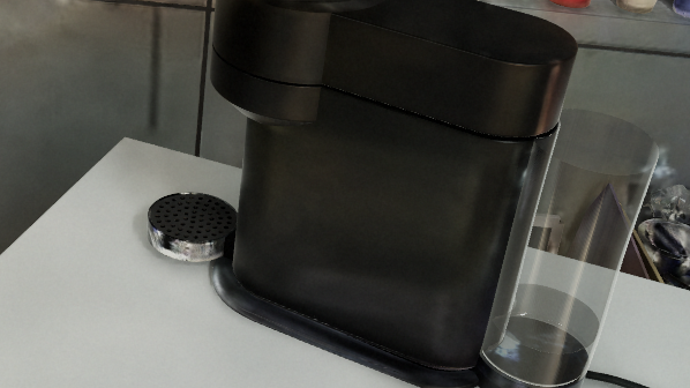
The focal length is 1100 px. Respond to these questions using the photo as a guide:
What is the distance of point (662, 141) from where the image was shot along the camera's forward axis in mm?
1710

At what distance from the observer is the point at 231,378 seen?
90.3 centimetres

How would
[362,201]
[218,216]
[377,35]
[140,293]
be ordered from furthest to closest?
1. [218,216]
2. [140,293]
3. [362,201]
4. [377,35]

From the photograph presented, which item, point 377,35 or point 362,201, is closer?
point 377,35

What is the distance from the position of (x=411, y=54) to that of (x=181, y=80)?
2.744ft

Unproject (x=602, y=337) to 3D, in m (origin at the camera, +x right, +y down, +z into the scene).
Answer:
(0.238, 0.133, 1.026)

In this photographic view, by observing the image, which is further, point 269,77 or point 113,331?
point 113,331

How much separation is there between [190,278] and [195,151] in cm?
67.4

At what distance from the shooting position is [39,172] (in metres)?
1.661

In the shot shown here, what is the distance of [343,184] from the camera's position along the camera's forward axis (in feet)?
2.922

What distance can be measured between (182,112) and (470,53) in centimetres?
89.3

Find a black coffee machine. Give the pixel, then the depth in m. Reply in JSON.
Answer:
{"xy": [373, 189], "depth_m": 0.881}

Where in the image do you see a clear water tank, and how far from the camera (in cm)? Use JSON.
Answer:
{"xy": [553, 267], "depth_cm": 84.9}

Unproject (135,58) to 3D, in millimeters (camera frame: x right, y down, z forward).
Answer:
(-302, -195, 1576)

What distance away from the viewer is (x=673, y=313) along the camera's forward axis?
3.531 ft

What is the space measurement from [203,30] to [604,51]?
580 mm

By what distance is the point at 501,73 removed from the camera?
795mm

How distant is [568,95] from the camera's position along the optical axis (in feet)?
5.437

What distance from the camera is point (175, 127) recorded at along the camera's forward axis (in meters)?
1.638
